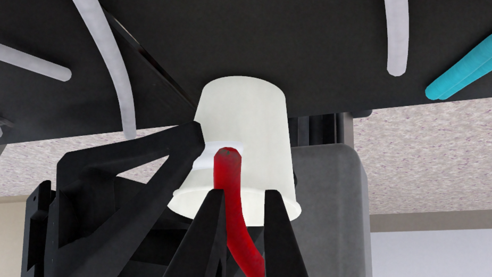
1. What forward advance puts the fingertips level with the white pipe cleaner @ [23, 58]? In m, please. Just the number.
0.083
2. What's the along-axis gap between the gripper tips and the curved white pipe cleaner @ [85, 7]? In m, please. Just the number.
0.064
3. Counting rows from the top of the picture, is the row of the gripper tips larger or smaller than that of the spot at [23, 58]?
larger
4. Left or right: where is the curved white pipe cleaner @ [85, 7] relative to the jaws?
left
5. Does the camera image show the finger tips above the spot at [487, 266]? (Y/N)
Y
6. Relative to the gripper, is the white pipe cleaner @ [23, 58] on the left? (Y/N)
Y
